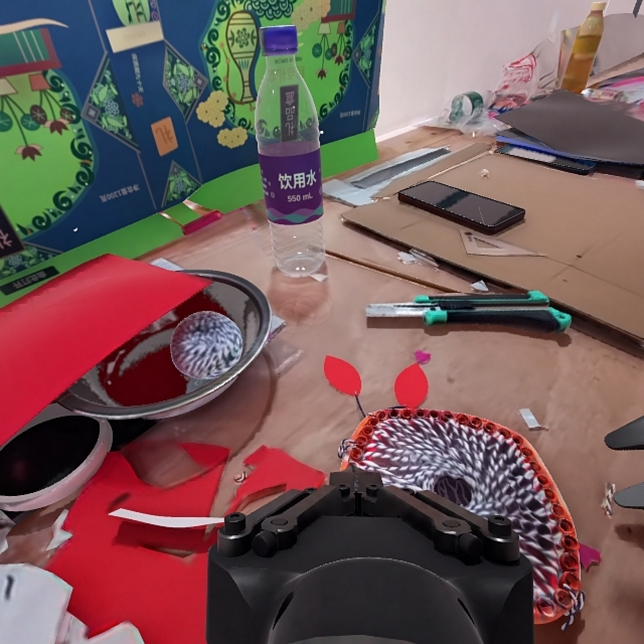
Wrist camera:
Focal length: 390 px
* **farther target (the red card sheet at column 35, row 354, the triangle ruler at column 473, row 249):** triangle ruler
* **nearest to cam (the spot at pixel column 73, row 209|the dark grey card sheet at column 577, row 123):** spot at pixel column 73, row 209
* **est. distance the small ball at column 215, row 344 to the red card sheet at column 35, row 354 (cm):** 13.2
* **nearer item, the dark grey ruler at column 409, row 164 vs the small ball at column 215, row 344:** small ball
* **farther from viewpoint the clear water bottle at column 290, row 119 vs the spot at pixel column 201, row 346:** clear water bottle at column 290, row 119
* **the spot at pixel column 221, row 382 observed depth (cm):** 25.7
